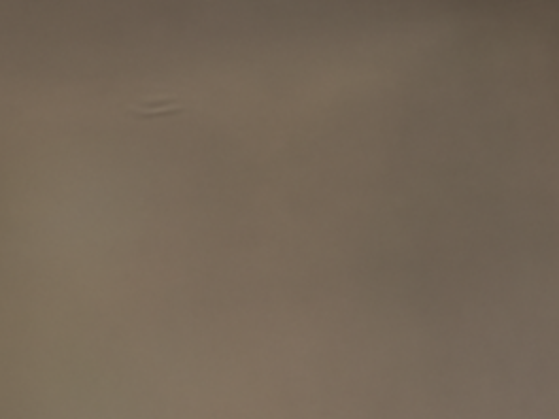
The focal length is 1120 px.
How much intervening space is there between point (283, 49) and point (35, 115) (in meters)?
0.066

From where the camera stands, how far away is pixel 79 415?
0.832 feet

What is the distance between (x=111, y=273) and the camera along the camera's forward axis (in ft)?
0.883

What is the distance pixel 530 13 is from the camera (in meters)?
0.297

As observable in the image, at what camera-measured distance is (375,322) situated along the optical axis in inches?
10.23

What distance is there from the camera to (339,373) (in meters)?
0.255

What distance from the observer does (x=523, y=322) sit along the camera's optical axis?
10.16 inches

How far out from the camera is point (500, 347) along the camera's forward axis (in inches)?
10.06

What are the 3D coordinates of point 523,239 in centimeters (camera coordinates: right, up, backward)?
(5.9, -0.7, -26.8)

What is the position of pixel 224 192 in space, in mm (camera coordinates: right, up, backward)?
(-14, 4, -277)

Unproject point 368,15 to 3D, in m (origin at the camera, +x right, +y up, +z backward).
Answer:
(0.024, 0.051, -0.299)

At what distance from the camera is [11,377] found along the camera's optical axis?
0.848 feet

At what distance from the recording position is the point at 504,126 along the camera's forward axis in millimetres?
282
